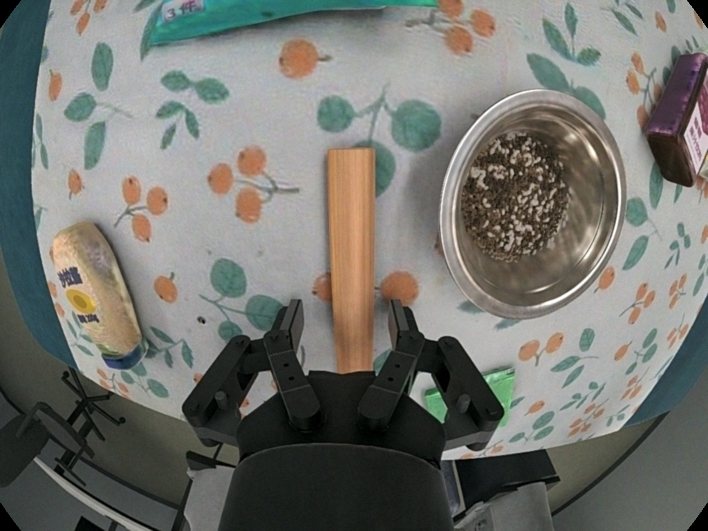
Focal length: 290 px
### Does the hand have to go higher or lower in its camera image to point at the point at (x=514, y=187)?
Up

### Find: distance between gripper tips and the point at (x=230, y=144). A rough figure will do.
13cm

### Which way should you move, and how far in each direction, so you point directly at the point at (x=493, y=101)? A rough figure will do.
9cm right, 14cm up

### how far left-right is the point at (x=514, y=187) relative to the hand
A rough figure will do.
11cm right

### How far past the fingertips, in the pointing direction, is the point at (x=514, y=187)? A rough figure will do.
1cm

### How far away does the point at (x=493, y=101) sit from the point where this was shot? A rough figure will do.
15cm

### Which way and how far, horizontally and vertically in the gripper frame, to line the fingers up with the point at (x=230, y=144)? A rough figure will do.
7cm left, 11cm up

